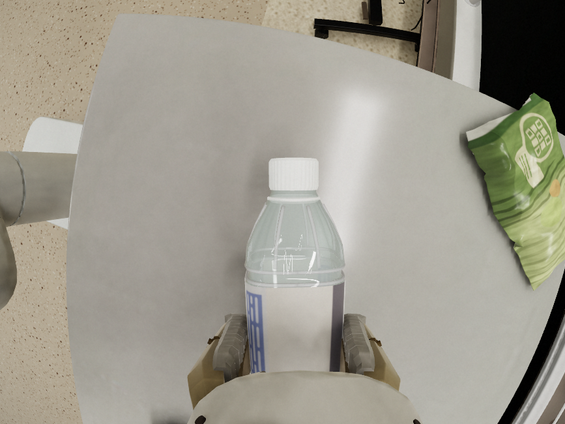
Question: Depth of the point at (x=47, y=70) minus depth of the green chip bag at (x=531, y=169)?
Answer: That's about 32.7 inches.

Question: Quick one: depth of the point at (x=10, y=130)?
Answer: The depth is 42.6 inches.

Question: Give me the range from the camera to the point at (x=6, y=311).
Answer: The depth is 46.8 inches.

